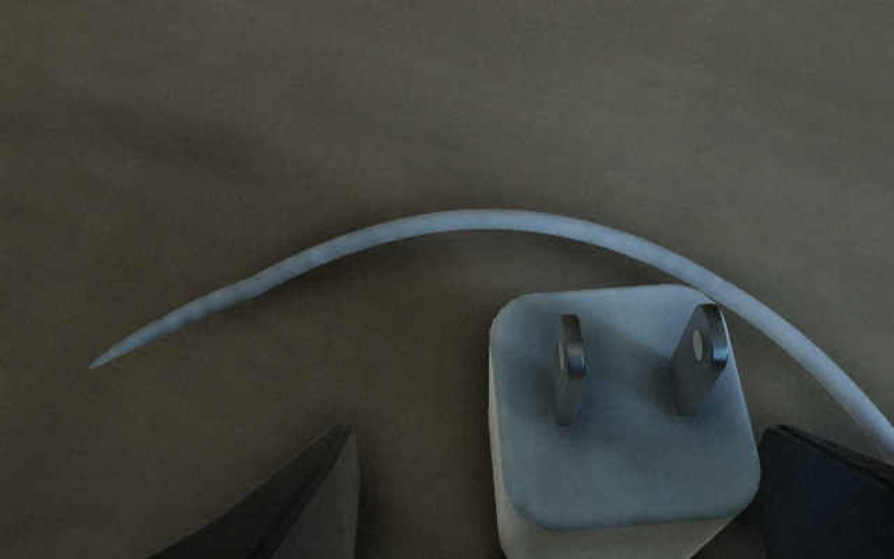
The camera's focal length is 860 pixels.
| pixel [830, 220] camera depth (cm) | 13.2 |
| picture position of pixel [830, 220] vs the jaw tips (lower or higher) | higher |
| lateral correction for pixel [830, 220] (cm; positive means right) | 4.5 |
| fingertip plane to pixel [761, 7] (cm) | 8.2 |
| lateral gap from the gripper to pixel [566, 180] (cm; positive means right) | 0.5 |
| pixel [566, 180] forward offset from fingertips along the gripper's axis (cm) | 4.7 |
